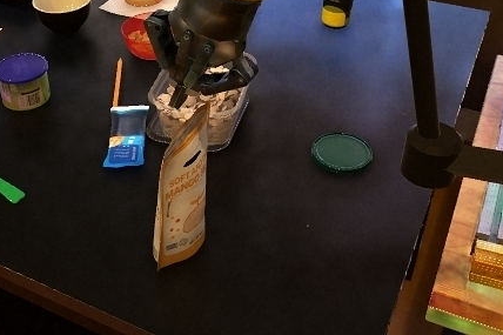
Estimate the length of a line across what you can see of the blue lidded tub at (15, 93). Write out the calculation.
Actual size ≈ 8.0 cm
Opposite edges: (1, 97), (49, 89)
Apparent size = √((49 − 1)² + (97 − 89)²) = 49 px
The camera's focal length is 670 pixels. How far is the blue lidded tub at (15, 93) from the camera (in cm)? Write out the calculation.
Distance = focal length × actual size ÷ apparent size = 670 × 8.0 ÷ 49 = 109.4 cm
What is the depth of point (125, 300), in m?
0.802
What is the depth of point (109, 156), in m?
1.000
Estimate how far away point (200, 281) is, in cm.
82.0
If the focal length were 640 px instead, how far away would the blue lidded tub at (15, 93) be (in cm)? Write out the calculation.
Distance = focal length × actual size ÷ apparent size = 640 × 8.0 ÷ 49 = 104.5 cm
